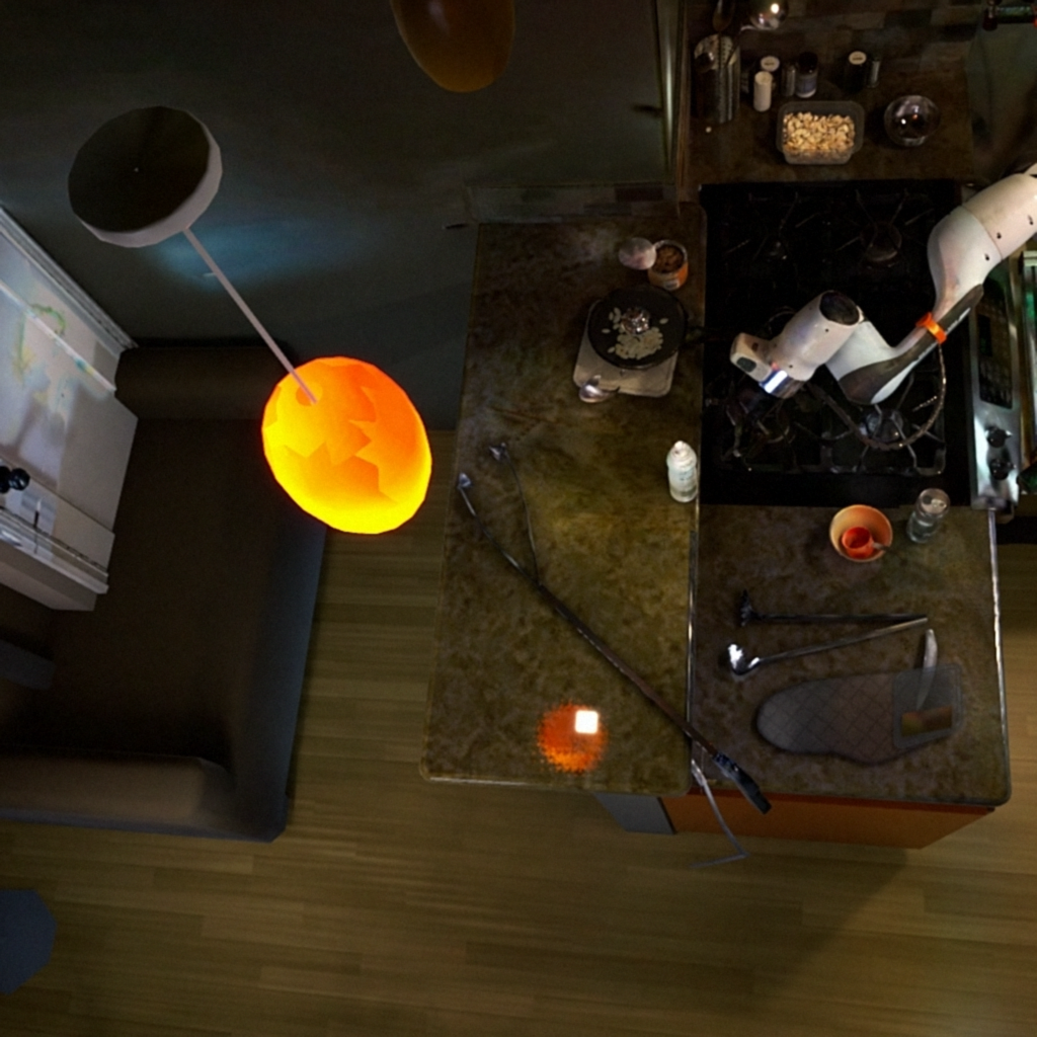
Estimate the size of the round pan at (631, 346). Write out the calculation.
Actual size ≈ 19.2 cm
Opposite edges: (589, 326), (685, 326)
Size in the image = 685 − 589 = 96 px
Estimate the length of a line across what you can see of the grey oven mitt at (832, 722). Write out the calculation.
Actual size ≈ 24.7 cm
Opposite edges: (758, 730), (894, 716)
Size in the image = √((894 − 758)² + (730 − 716)²) = 137 px
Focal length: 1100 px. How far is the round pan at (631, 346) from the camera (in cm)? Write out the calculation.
Distance from the camera = focal length × actual size / size in the image = 1100 × 19.2 / 96 = 220.0 cm
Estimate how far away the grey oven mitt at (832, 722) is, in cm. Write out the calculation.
Distance from the camera = focal length × actual size / size in the image = 1100 × 24.7 / 137 = 198.3 cm
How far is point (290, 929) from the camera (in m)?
3.02
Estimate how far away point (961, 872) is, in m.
2.78
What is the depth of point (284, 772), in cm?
305.9
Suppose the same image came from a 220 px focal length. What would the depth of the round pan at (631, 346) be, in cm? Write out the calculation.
Distance from the camera = focal length × actual size / size in the image = 220 × 19.2 / 96 = 44.0 cm
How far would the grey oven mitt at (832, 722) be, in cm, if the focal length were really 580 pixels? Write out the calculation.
Distance from the camera = focal length × actual size / size in the image = 580 × 24.7 / 137 = 104.6 cm
